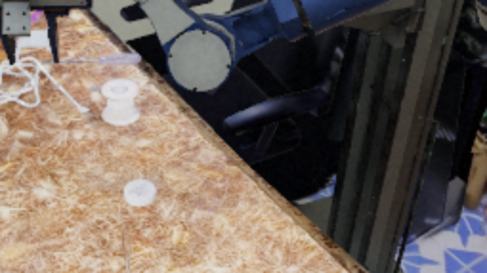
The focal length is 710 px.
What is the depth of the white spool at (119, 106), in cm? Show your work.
Real span ≈ 6.6 cm
Edge pixels: (119, 78), (119, 126)
Apparent span = 126 − 78 = 48 px
Depth = focal length × real span / apparent span = 710 × 6.6 / 48 = 97.6 cm
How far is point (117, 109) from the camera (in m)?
0.97
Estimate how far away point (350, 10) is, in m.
0.69
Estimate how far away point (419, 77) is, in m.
1.24
